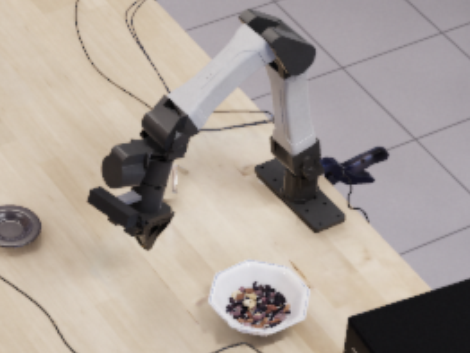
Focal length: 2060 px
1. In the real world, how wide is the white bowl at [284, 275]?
0.16 m
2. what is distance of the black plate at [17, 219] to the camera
3.65 m
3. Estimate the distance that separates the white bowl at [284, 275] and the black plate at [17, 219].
0.49 m
